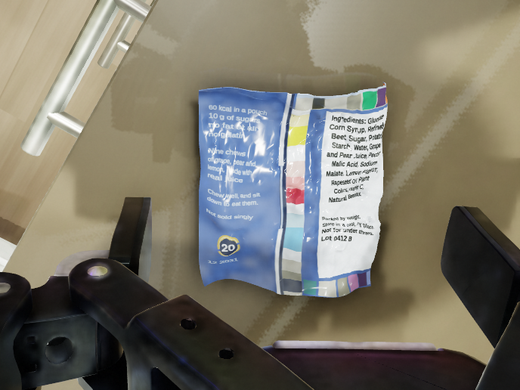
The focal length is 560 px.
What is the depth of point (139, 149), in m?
0.192
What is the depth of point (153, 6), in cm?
17.5
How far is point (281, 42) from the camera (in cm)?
18.0
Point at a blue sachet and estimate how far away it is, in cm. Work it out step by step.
Pixel: (273, 219)
Edge pixels: (198, 189), (383, 189)
Span in pixels = 383 - 198 = 185 px
Physical span ~ 6.4 cm
Depth = focal length * physical span / span in pixels = 560 * 6.4 / 185 = 19.4 cm
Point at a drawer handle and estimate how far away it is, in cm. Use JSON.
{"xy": [102, 22], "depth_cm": 28.8}
